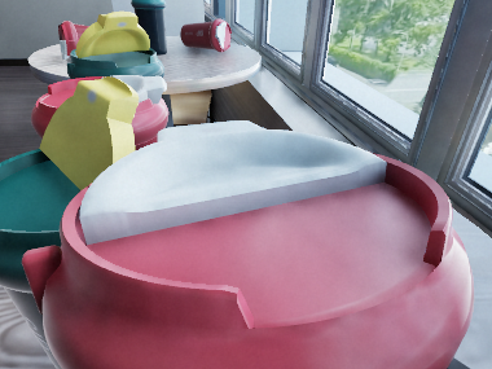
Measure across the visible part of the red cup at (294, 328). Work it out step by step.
Actual size ≈ 6.3 cm
Edges: (44, 328), (468, 328)
Size in pixels = 468 - 44 = 424 px
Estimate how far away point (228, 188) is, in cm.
7.6
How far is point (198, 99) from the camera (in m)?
1.61
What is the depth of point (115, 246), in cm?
6.5
